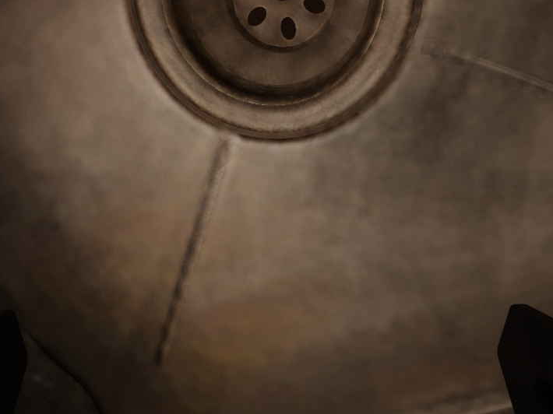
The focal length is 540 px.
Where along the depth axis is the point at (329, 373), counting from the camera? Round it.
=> The point at (329, 373) sits about 25cm away.
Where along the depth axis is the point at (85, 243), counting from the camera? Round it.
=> The point at (85, 243) sits about 25cm away.
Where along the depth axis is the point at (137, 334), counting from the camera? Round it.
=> The point at (137, 334) sits about 27cm away.
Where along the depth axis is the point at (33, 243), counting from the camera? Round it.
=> The point at (33, 243) sits about 26cm away.
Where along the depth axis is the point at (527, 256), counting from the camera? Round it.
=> The point at (527, 256) sits about 21cm away.
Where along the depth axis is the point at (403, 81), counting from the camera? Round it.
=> The point at (403, 81) sits about 20cm away.
